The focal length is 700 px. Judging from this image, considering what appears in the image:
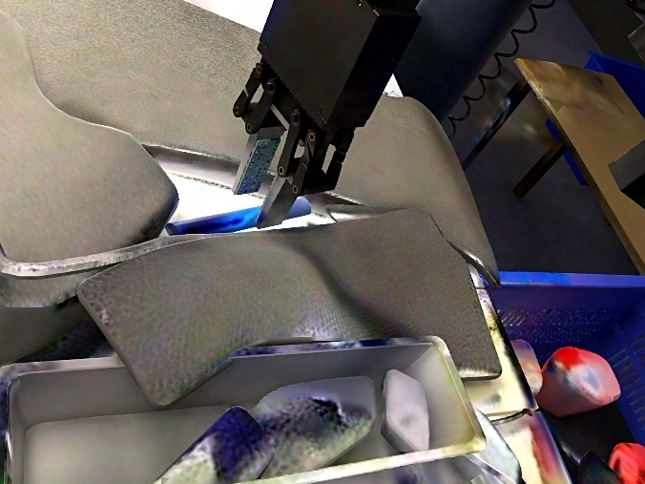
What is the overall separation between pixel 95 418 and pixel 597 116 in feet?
5.12

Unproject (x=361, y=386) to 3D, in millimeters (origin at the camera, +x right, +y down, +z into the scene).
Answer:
(28, 101, 491)

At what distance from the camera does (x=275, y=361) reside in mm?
462

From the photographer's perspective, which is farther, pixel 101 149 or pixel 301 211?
pixel 301 211

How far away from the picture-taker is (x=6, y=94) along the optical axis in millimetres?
466

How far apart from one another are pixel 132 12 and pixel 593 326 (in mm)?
864

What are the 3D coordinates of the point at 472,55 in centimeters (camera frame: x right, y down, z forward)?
(25.0, -30.9, 112.5)

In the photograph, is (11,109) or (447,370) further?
(447,370)

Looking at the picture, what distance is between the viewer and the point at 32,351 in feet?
1.50

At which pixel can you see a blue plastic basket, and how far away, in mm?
(643,294), 1096 mm

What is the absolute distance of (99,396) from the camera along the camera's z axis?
1.418 ft

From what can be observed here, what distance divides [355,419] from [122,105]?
32.4cm

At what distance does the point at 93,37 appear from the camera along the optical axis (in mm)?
633

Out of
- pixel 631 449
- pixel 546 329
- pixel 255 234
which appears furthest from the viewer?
pixel 546 329

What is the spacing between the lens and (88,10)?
0.65 metres

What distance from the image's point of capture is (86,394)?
1.399ft

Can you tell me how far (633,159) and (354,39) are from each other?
10.97 inches

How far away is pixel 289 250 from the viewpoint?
1.781 ft
